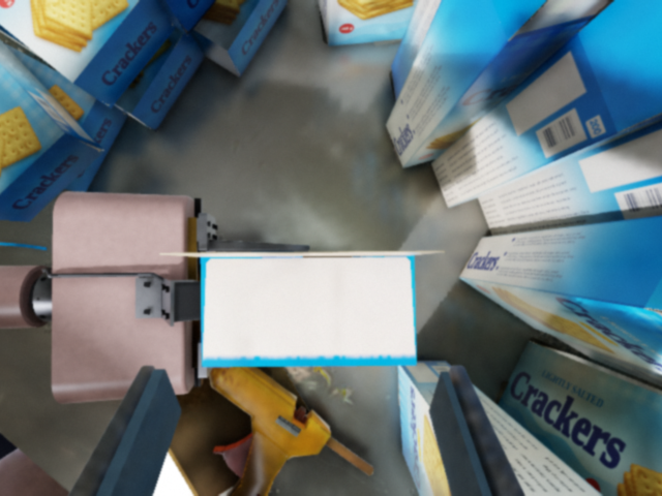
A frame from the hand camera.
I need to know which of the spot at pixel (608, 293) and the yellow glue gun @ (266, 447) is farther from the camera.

The yellow glue gun @ (266, 447) lies farther out.

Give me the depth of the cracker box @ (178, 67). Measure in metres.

About 0.390 metres from the camera.

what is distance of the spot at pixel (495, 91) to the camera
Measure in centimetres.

I'd estimate 25.1 centimetres.

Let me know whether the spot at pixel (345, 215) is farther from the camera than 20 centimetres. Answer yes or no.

yes

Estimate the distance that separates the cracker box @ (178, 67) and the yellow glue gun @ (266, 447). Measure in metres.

It's about 0.438 metres.

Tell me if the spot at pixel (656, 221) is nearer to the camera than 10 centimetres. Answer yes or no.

no

